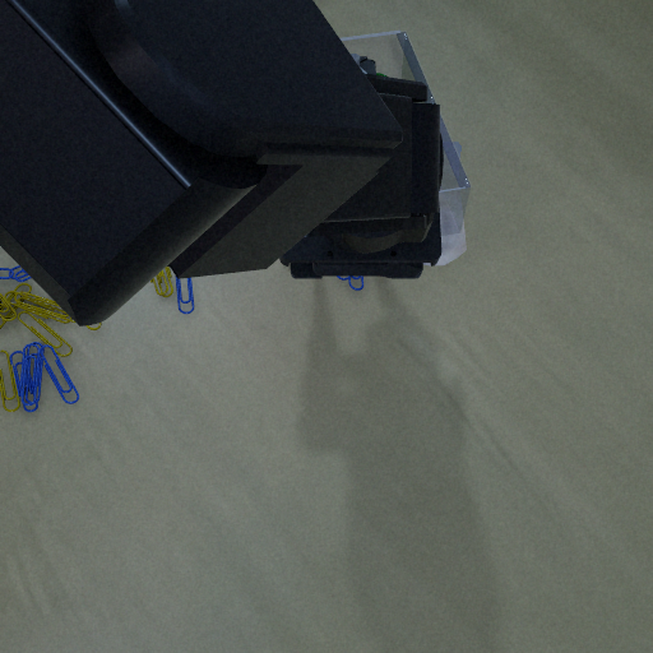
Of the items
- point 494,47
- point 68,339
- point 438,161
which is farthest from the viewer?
point 494,47

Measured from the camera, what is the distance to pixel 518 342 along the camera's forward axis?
944 mm

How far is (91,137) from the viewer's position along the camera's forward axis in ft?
1.522

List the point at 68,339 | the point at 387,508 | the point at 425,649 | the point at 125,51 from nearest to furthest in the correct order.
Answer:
the point at 125,51
the point at 425,649
the point at 387,508
the point at 68,339

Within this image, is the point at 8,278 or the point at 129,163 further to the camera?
the point at 8,278

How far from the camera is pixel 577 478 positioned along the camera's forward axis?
88.0 centimetres

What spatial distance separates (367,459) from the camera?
88.1cm

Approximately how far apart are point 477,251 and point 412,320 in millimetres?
81

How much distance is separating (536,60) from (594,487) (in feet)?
1.307

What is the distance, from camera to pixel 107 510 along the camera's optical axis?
2.788 feet

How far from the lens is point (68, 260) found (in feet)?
1.592

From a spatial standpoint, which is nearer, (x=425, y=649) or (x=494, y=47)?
(x=425, y=649)

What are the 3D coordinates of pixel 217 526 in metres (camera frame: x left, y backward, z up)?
(0.067, -0.847, -0.122)

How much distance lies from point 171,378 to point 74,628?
184 millimetres

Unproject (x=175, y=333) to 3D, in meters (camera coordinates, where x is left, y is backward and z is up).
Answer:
(0.102, -0.935, -0.005)

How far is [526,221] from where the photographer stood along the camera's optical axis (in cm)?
101.2

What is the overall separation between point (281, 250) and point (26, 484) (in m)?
0.320

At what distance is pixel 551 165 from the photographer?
104.8 centimetres

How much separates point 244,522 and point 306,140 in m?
0.382

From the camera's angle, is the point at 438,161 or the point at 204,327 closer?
the point at 438,161

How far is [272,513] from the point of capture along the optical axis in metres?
0.854

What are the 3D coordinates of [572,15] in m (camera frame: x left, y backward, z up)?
(-0.204, -1.155, 0.258)

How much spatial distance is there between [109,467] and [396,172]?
0.297 metres
